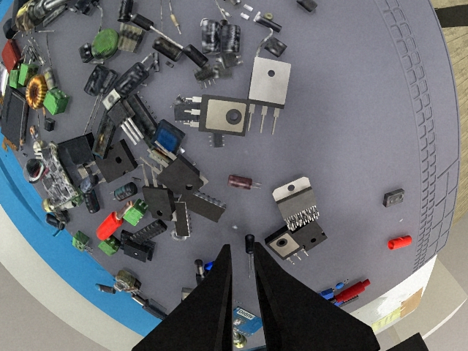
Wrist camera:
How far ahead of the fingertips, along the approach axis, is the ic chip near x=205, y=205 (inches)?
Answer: Looking down the gripper's axis, the fingertips are behind the ic chip near x=205, y=205 by 0.3 inches.
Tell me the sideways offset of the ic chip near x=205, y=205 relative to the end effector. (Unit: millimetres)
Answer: Measured left/right from the fingertips, the ic chip near x=205, y=205 sits 18 millimetres left.
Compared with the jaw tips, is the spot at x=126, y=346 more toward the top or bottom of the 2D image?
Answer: The spot at x=126, y=346 is nearer the bottom of the 2D image than the jaw tips.
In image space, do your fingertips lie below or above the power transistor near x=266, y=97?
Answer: In the shot, the fingertips are below the power transistor near x=266, y=97.
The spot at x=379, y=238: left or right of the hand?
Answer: The spot at x=379, y=238 is positioned to the gripper's right.
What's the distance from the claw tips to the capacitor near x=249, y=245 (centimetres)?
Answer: The distance from the fingertips to the capacitor near x=249, y=245 is 0.7 centimetres.
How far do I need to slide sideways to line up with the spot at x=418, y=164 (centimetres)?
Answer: In the left-right direction, the spot at x=418, y=164 is displaced from the claw by 12.4 centimetres right.
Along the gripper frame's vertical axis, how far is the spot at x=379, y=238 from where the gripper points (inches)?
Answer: For the arm to point straight at the spot at x=379, y=238, its up/down shift in gripper coordinates is 0.6 inches down.
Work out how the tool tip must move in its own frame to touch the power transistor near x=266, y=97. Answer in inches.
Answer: In the end effector's own frame, reaching the power transistor near x=266, y=97 takes a move of 0.4 inches right, 3.0 inches up and 0.2 inches forward.
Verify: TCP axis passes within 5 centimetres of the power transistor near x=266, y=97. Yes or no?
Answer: no
